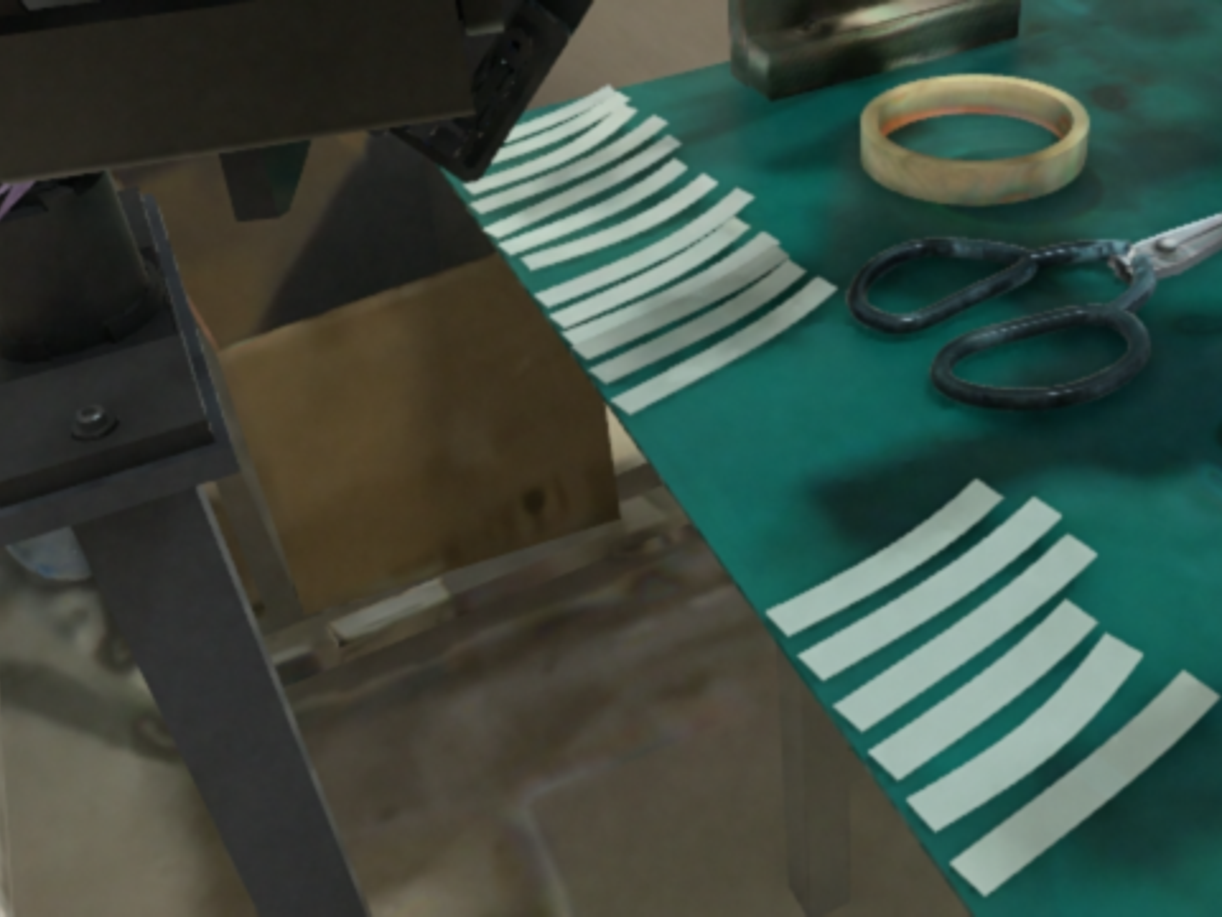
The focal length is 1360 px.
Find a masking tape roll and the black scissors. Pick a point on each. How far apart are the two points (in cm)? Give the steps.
Masking tape roll: pixel (879, 151), depth ≈ 61.2 cm
Black scissors: pixel (1149, 263), depth ≈ 53.2 cm
Difference across the image ≈ 11.4 cm
Depth difference = 61.2 − 53.2 = 8.0 cm
Straight-line distance = √(difference across the image² + depth difference²) = √(11.4² + 8.0²) = 13.9 cm
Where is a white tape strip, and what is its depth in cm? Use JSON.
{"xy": [1009, 767], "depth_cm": 36.0}
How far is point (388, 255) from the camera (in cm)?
150.5
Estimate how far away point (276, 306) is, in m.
1.50
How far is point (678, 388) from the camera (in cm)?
50.3
